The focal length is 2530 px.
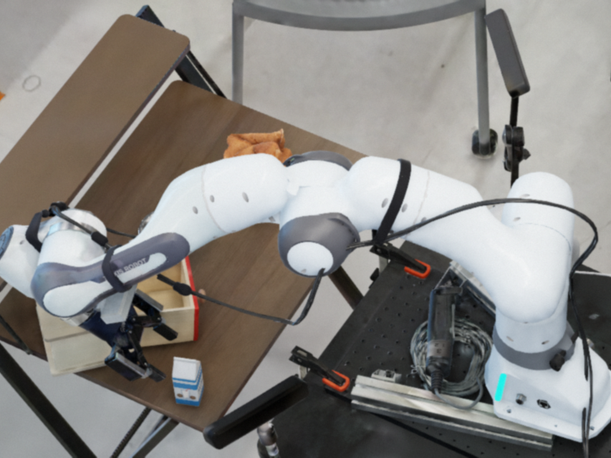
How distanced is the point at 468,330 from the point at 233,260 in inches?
16.96

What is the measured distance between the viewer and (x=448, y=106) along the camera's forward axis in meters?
5.44

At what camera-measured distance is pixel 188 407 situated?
13.535ft

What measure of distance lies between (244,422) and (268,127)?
88.6 cm

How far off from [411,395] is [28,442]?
3.769 ft

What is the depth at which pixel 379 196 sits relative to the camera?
12.136 ft

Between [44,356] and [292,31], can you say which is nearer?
[44,356]

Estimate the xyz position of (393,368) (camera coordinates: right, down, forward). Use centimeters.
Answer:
(14.4, 22.9, 413.4)

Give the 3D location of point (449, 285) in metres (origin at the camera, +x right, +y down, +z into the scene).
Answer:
(0.241, 0.095, 4.224)

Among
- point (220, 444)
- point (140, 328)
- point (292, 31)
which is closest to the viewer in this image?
point (220, 444)

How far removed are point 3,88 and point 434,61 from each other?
94.3cm

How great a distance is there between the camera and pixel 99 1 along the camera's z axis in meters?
5.67

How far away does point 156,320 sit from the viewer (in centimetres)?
405.7

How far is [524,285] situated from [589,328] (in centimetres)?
52.2

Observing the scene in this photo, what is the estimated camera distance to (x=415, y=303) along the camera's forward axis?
13.832 feet

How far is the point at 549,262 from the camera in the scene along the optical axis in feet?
12.17

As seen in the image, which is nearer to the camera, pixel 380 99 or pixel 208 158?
pixel 208 158

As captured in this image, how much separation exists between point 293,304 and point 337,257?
544 millimetres

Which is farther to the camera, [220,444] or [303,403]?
[303,403]

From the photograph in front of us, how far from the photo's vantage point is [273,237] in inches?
170.71

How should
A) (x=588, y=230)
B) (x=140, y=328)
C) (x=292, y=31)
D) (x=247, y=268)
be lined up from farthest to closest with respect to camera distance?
(x=292, y=31), (x=588, y=230), (x=247, y=268), (x=140, y=328)

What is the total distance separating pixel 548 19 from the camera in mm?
5583

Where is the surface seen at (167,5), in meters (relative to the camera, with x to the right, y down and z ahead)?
(-0.308, -0.501, 5.650)
